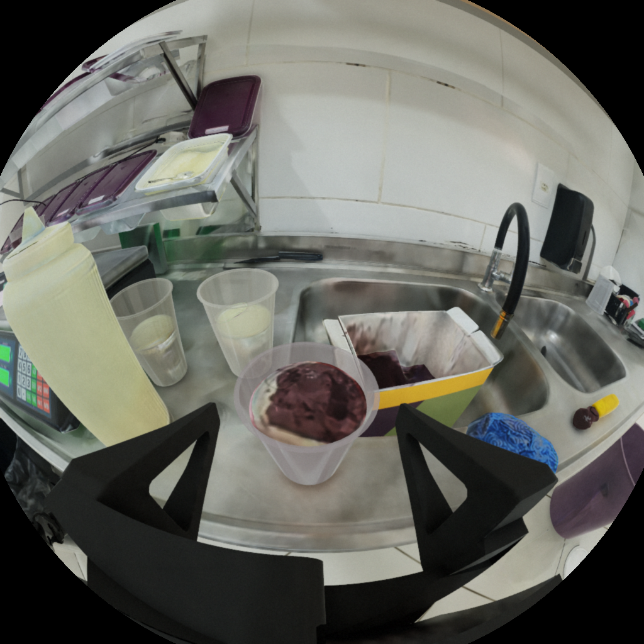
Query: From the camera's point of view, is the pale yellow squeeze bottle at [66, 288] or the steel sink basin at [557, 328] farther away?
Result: It's the steel sink basin.
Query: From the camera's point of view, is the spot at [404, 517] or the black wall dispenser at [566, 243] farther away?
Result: It's the black wall dispenser at [566, 243].
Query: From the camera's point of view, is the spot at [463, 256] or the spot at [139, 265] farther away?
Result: It's the spot at [463, 256].
